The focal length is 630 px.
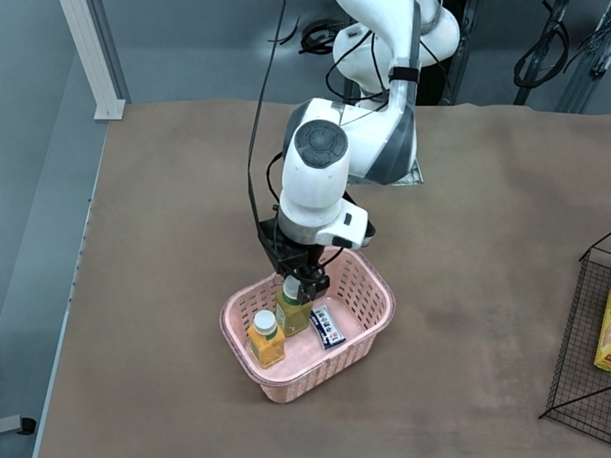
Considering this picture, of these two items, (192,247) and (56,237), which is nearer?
(192,247)

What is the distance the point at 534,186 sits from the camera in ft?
4.931

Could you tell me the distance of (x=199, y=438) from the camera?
1160mm

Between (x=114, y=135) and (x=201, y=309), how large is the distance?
54.7 centimetres

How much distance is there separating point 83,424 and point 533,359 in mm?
881

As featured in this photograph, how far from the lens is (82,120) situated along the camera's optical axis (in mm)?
2629

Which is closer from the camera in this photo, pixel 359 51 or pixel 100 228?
pixel 359 51

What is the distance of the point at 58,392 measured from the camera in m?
1.203

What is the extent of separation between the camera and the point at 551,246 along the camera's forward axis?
4.622 ft

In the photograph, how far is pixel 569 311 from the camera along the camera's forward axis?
131.9 cm

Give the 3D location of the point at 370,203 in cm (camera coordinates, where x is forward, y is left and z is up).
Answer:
(146.5, -15.1, 5.9)

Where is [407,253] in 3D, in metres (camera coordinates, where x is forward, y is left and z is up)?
(1.392, -0.227, -0.054)

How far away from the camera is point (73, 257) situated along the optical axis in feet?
7.414

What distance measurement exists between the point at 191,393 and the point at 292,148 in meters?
0.621

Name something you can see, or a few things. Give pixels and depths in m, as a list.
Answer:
- orange bottle (264,353): 1.170 m
- packet (325,322): 1.265 m
- wire shelf (552,407): 1.139 m

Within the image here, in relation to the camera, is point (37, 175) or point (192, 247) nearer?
point (192, 247)

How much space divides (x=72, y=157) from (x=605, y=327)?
6.714 feet

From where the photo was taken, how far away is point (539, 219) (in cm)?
144.9
